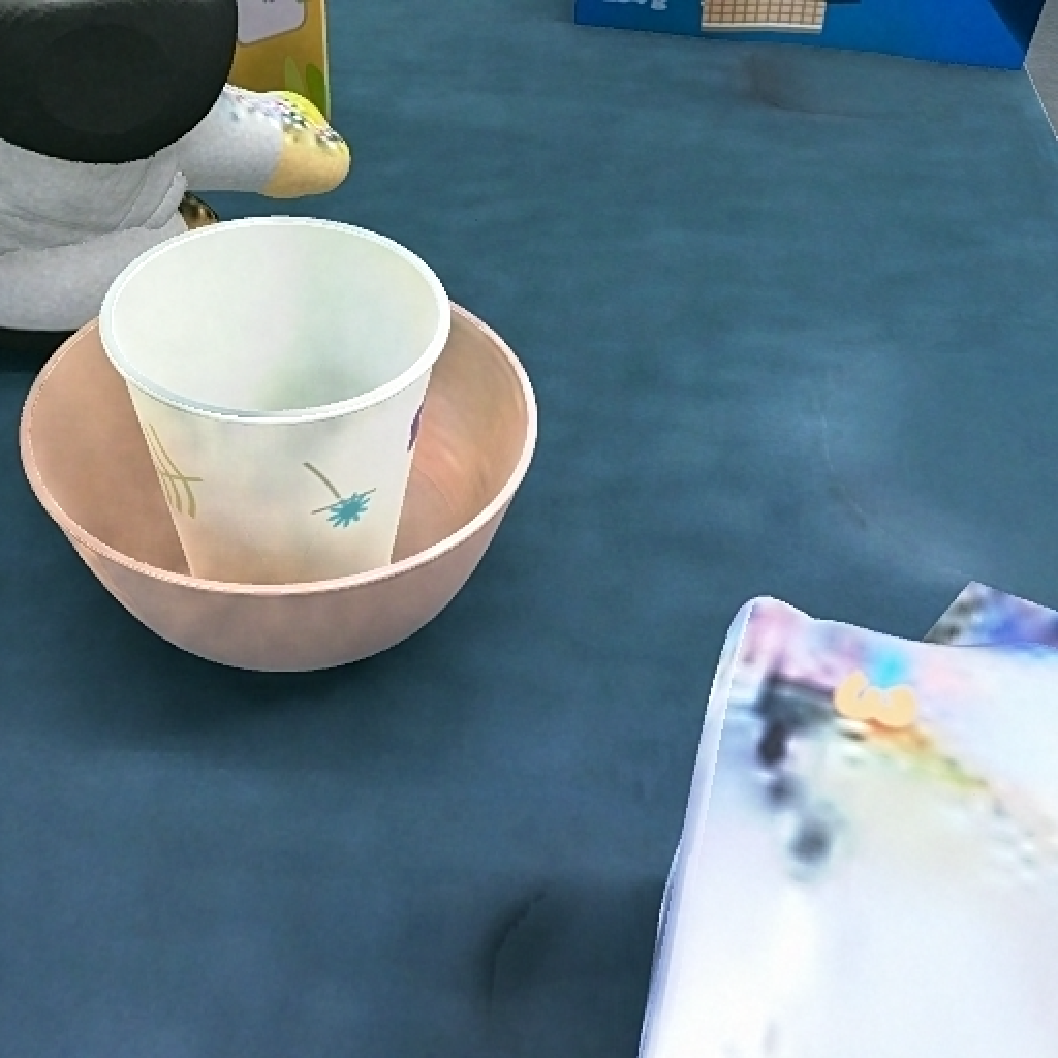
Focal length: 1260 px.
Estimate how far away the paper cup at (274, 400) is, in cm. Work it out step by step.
Real span ≈ 6.2 cm
Opposite edges: (132, 400), (423, 400)
Apparent span = 423 - 132 = 291 px
Distance = focal length * real span / apparent span = 1260 * 6.2 / 291 = 26.8 cm
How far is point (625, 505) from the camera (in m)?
0.370
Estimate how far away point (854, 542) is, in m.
0.366
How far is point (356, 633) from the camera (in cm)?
28.3
